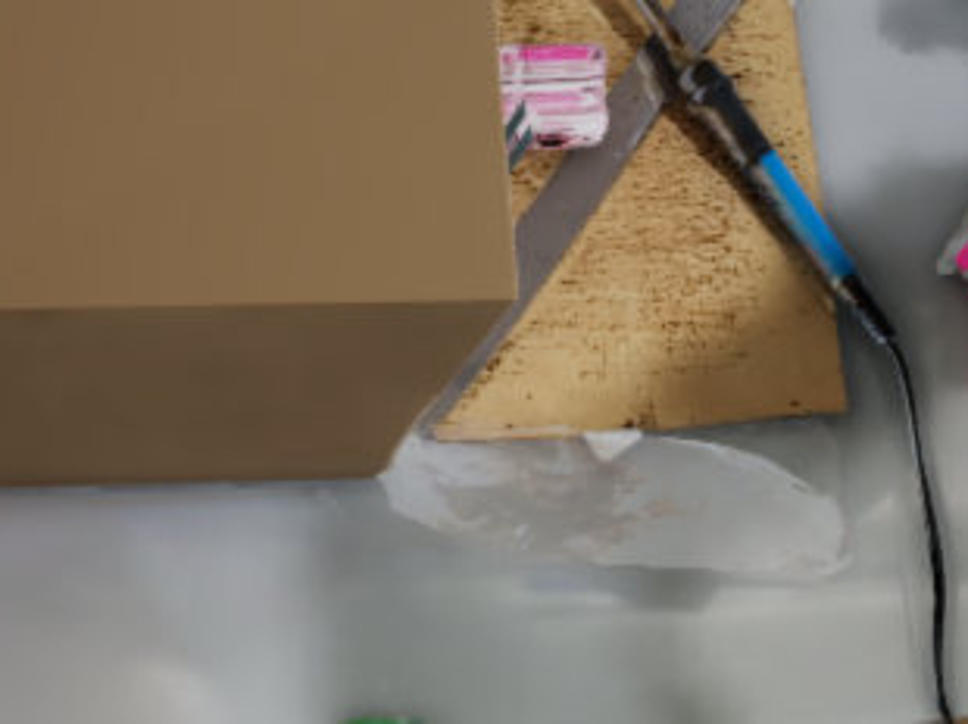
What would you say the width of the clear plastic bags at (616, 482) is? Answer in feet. 0.2ft
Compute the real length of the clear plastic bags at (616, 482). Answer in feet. 0.7ft
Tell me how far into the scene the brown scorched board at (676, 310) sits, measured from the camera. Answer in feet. 6.7ft
